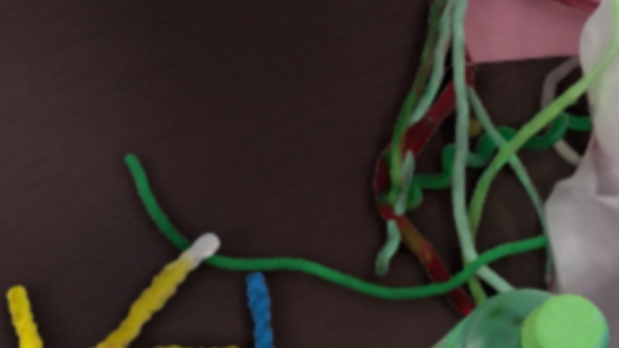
Distance, the long dark green strand @ (396,142) to point (398,179)? Answer in a sentence.
From the long dark green strand @ (396,142) to point (398,179) it is 2.2 cm.

Does the long dark green strand @ (396,142) lie beyond 28 cm of the camera? Yes or no?
yes

What distance is point (345,203) from the camera at? Answer in a sentence.
From the lens, point (345,203) is about 66.8 cm away.

What depth does the camera see point (285,47) at? Answer in a sentence.
Measured from the camera, point (285,47) is 69.9 cm away.

Can you tell how far point (368,331) is from the camera? Answer in a sentence.
The estimated depth of point (368,331) from the camera is 64.2 cm.

is the camera less than 36 cm away from point (150,55)
Yes or no?
no

Along the viewing direction, how far away is point (442,135)? Answer in a sentence.
The camera depth at point (442,135) is 69.3 cm.

If I'm looking through this camera, how far away is point (351,312)? Answer in a sentence.
Point (351,312) appears at a camera distance of 64.5 cm.

